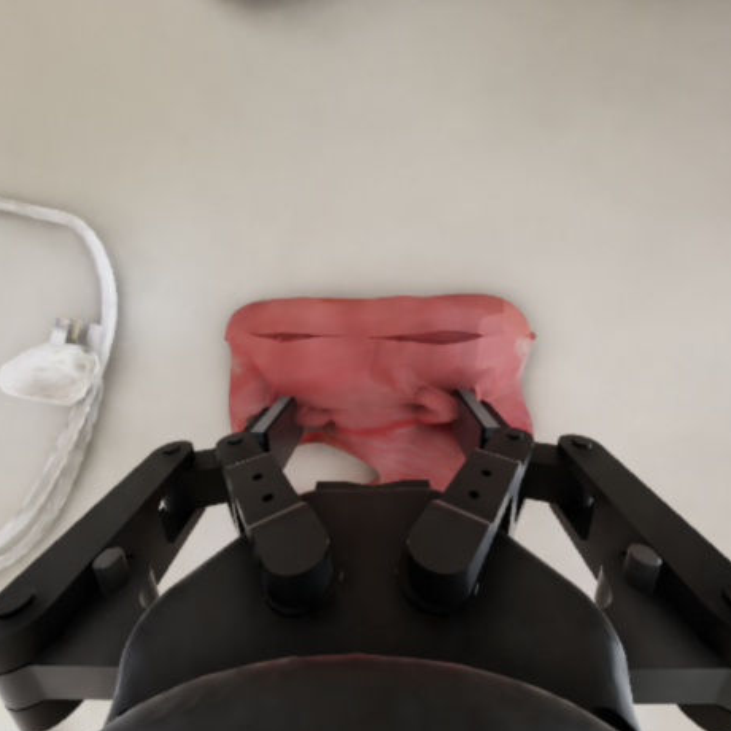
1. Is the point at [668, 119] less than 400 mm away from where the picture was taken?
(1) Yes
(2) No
1
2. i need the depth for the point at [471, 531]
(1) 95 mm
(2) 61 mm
2
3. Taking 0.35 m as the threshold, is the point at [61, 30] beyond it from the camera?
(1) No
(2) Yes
1
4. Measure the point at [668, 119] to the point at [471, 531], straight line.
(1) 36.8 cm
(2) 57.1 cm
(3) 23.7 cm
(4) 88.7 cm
3
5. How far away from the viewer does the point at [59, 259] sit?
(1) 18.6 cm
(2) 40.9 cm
1
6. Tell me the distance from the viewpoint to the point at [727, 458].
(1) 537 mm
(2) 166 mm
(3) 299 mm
2
